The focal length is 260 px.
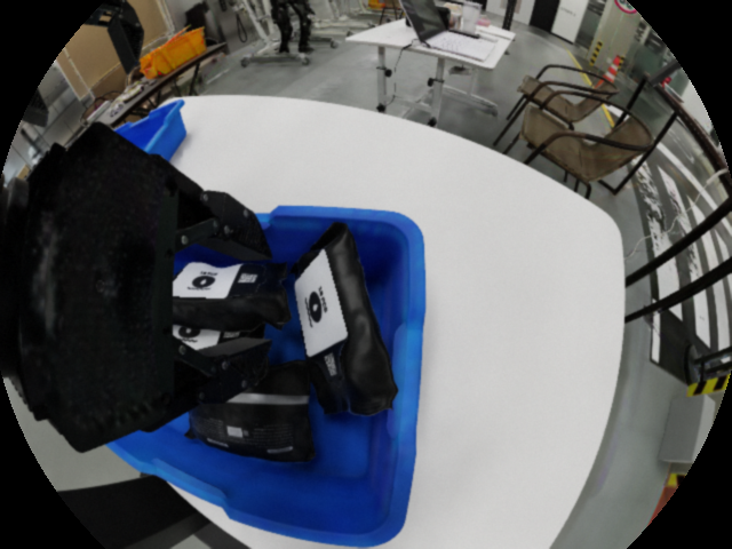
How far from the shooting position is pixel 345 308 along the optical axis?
0.17 metres

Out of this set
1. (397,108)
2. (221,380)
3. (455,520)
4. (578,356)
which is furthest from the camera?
(397,108)

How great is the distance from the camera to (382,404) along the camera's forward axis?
144 mm

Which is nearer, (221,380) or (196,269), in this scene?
(221,380)

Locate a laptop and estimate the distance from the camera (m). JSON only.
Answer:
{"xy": [422, 12], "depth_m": 0.632}

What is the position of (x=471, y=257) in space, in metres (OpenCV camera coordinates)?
(0.112, -0.018, 0.260)

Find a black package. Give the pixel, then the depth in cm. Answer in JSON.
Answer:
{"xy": [228, 288], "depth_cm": 19.5}

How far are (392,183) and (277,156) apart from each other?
0.18m

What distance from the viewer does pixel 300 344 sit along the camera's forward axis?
8.94 inches

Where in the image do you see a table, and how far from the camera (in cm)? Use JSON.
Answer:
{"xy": [397, 29], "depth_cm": 81.5}

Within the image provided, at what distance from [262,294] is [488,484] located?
266mm

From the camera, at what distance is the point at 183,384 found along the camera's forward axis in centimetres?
9.4

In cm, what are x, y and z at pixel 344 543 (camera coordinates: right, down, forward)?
(-1.3, 16.4, 9.7)

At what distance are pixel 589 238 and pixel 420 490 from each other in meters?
0.37

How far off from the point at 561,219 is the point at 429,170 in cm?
19.5

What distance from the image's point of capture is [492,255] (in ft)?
0.85

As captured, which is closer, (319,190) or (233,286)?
(233,286)

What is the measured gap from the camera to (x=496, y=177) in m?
0.31

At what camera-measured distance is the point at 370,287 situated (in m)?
0.25

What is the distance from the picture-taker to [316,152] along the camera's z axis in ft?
1.10

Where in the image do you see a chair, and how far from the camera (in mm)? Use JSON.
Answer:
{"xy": [530, 84], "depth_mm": 1108}
